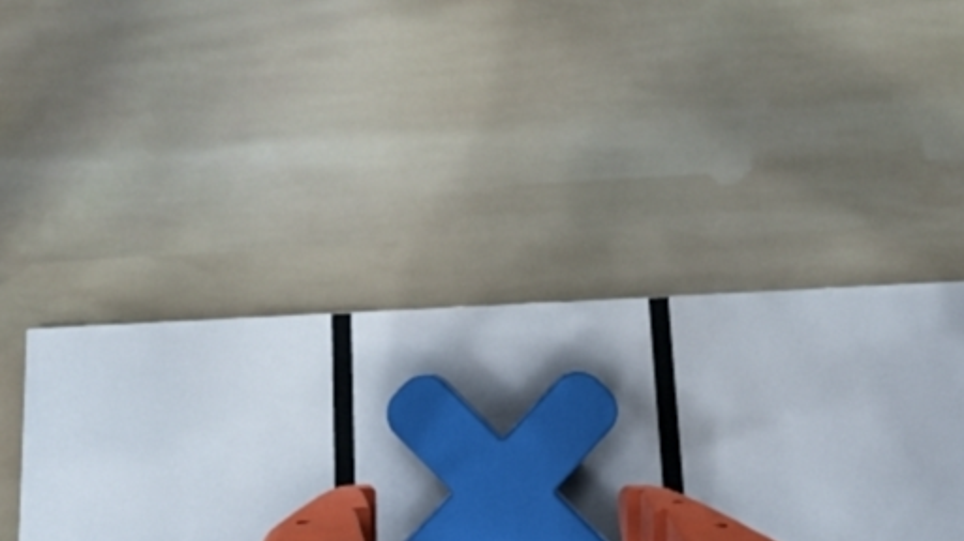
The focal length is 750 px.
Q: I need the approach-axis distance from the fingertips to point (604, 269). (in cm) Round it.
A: Looks like 2 cm.
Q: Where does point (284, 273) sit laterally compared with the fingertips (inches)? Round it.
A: Around 2 in to the left.
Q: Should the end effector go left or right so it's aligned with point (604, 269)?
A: Right, I think.
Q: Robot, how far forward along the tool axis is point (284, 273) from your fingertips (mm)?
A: Still 24 mm.
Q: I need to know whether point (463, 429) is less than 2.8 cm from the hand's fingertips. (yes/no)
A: yes
